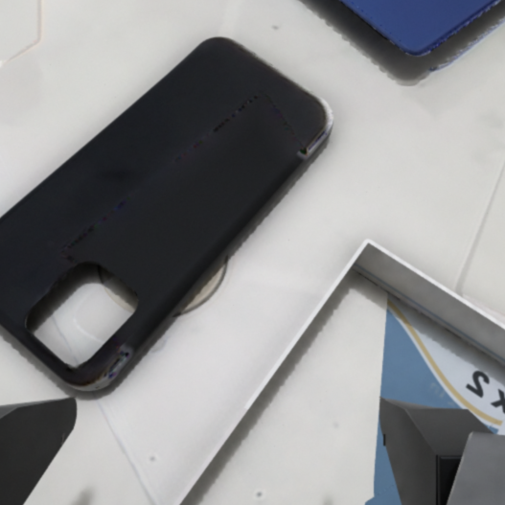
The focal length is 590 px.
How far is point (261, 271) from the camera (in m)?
0.235
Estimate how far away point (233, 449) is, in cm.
20.4
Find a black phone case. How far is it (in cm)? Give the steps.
Location: (177, 208)
Endpoints: (17, 340), (265, 60)
Span in the image = sqrt((265 - 17)^2 + (340 - 60)^2) = 374 px
Actual span ≈ 15.4 cm
Distance = focal length * actual span / span in the image = 590 * 15.4 / 374 = 24.3 cm
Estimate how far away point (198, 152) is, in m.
0.242
